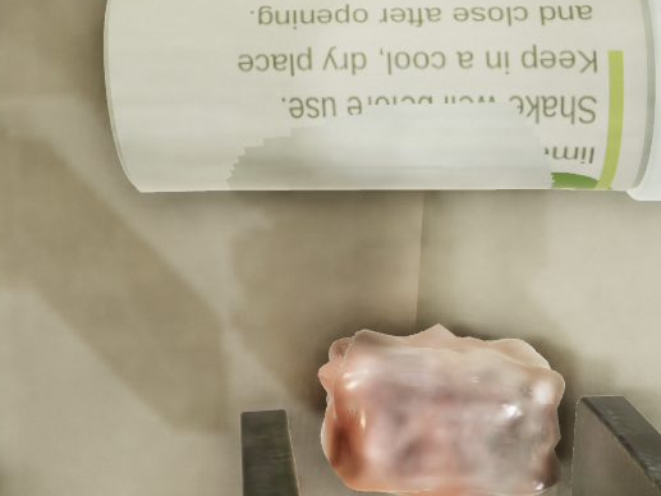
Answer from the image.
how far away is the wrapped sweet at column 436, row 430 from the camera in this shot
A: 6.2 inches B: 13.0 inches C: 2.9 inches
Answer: A
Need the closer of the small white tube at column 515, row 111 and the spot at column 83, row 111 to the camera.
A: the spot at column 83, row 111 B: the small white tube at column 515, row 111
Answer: B
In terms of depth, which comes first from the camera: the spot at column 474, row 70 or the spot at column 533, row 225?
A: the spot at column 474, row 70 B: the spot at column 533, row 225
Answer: A
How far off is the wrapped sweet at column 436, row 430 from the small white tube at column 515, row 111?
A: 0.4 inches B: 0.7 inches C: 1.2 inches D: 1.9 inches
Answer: D
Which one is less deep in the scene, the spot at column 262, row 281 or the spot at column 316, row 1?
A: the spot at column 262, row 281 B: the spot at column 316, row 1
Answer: B
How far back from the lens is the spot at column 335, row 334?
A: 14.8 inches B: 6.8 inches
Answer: B
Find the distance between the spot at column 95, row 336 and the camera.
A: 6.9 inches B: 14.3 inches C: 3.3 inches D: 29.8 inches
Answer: A
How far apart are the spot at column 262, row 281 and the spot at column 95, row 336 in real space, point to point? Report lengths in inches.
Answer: 1.1 inches
